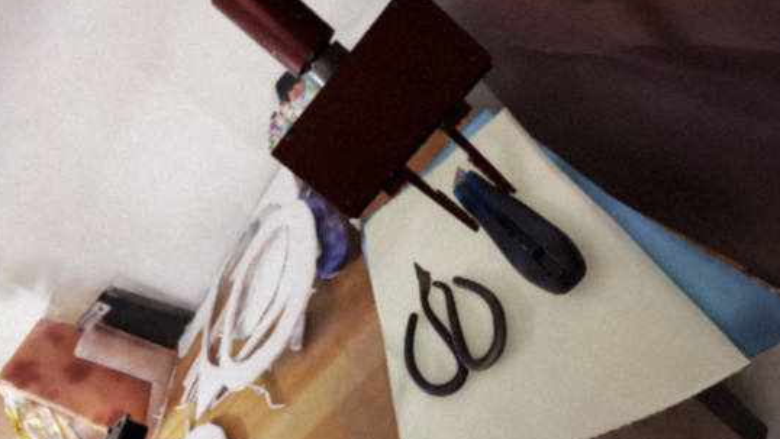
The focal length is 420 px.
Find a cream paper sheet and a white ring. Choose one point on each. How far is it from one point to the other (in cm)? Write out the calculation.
Cream paper sheet: at (628, 307), depth ≈ 24.9 cm
White ring: at (244, 371), depth ≈ 52.3 cm
Offset in the image plane ≈ 32.8 cm
Depth offset = 52.3 - 24.9 = 27.4 cm
Straight-line distance = sqrt(offset in the image plane^2 + depth offset^2) = sqrt(32.8^2 + 27.4^2) = 42.7 cm
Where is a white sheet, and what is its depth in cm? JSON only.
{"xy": [208, 393], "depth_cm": 60.7}
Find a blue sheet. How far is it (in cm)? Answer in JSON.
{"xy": [748, 329], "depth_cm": 20.8}
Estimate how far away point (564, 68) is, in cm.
47.9
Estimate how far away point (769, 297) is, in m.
0.209
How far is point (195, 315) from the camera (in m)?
0.848
